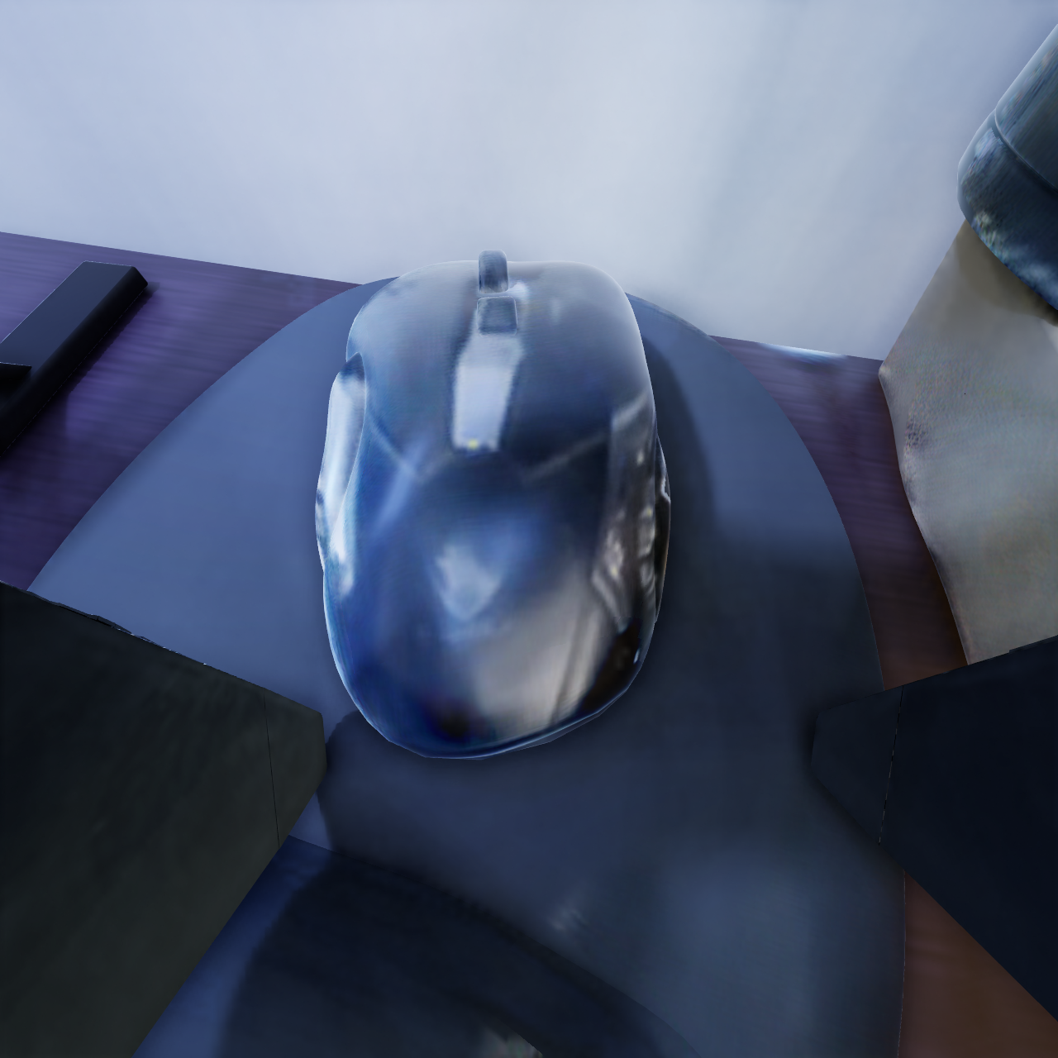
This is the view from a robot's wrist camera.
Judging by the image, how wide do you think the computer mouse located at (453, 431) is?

It's about 0.060 m across.

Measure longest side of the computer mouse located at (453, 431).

About 0.101 m.

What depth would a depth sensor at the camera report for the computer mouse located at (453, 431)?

Looks like 0.062 m.

